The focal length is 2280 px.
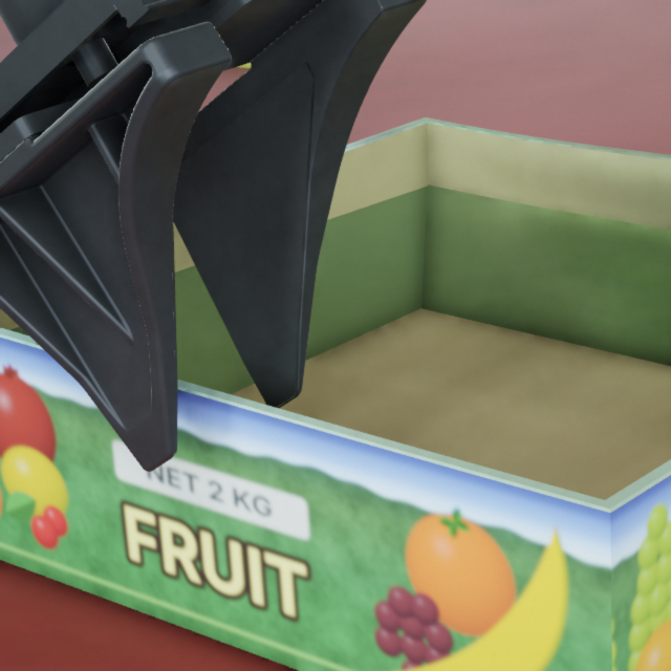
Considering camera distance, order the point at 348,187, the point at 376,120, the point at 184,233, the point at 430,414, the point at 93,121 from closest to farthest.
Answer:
the point at 93,121 < the point at 184,233 < the point at 430,414 < the point at 348,187 < the point at 376,120

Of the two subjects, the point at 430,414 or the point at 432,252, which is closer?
the point at 430,414

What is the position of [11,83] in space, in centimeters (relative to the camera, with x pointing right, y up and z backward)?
(-7.8, 6.1, -55.0)

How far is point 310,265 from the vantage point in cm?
59.4

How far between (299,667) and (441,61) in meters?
0.684

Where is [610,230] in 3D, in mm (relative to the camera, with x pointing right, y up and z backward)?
(97, 37, -801)

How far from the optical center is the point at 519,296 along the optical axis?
82.5 centimetres

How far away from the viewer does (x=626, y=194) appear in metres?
0.796

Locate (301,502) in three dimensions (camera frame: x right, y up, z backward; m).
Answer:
(-0.009, -0.043, -0.583)

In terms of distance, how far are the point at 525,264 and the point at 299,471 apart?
0.263 meters

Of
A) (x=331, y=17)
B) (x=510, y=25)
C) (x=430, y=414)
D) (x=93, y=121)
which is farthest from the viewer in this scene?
(x=510, y=25)

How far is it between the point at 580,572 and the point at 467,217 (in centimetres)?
32.4

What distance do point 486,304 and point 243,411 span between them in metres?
0.263

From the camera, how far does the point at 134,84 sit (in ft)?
1.696

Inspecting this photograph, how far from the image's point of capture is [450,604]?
0.560m

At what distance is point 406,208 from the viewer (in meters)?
0.841

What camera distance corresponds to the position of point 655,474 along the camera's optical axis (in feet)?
1.761

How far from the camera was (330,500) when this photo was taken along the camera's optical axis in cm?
57.5

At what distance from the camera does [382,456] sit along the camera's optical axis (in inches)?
22.01

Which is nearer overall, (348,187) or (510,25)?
(348,187)

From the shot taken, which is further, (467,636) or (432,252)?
(432,252)

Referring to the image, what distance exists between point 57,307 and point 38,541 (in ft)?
0.355

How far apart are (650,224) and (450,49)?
1.610 ft
